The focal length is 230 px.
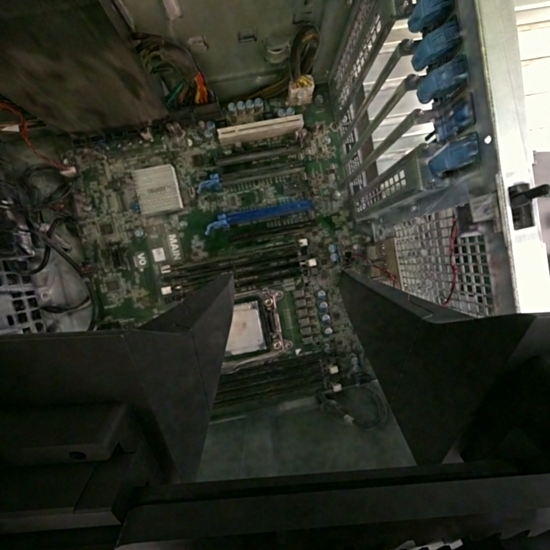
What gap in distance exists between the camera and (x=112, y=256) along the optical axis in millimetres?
234

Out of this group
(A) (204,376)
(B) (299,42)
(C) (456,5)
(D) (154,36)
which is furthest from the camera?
(B) (299,42)

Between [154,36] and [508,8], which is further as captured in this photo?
[154,36]

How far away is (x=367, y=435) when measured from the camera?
0.192m

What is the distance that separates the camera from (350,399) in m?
0.240

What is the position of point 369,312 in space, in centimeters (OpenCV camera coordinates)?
(3.5, 1.4, 8.6)

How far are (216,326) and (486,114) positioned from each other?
0.164 metres

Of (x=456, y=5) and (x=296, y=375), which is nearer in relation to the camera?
(x=456, y=5)

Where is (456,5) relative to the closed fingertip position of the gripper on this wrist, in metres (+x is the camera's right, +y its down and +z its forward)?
(0.087, -0.142, 0.006)

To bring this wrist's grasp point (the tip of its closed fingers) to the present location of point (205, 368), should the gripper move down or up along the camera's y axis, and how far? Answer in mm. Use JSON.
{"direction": "down", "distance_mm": 25}

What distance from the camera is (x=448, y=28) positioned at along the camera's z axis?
0.395 feet

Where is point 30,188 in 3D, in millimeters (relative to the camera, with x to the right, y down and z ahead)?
(-238, -85, 225)

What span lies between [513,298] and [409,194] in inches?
3.25

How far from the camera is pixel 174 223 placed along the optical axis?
241 millimetres

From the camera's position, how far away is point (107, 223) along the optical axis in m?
0.237

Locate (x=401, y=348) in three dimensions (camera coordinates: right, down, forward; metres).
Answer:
(0.039, 0.023, 0.070)

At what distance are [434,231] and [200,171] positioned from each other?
219 mm

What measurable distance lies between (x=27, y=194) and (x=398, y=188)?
407mm

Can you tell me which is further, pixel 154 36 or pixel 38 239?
pixel 38 239

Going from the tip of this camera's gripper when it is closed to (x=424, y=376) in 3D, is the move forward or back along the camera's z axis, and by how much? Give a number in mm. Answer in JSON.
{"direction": "back", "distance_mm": 49}

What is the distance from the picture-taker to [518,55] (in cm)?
9.7

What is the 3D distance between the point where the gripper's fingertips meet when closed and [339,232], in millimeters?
158

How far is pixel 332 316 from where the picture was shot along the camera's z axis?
0.253 metres

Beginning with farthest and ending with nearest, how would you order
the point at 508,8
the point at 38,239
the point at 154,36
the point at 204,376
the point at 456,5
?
the point at 38,239, the point at 154,36, the point at 456,5, the point at 508,8, the point at 204,376

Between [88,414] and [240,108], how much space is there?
10.59 inches

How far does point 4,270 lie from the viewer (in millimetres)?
220

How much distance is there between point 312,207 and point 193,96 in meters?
0.151
